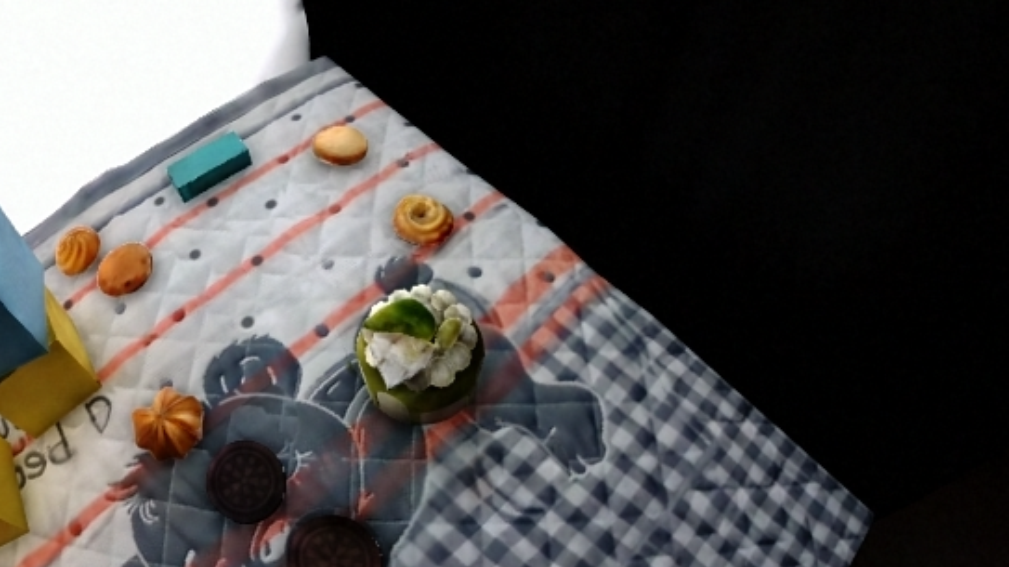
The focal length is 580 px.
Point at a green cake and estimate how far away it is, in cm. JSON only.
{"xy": [420, 333], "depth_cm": 27.3}
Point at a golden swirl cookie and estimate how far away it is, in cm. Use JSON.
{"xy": [419, 227], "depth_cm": 36.7}
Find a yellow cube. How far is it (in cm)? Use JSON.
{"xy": [64, 389], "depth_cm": 23.8}
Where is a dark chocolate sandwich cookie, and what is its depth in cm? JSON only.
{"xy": [344, 564], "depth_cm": 24.2}
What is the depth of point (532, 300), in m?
0.360
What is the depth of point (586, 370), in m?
0.338
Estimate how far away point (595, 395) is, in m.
0.330
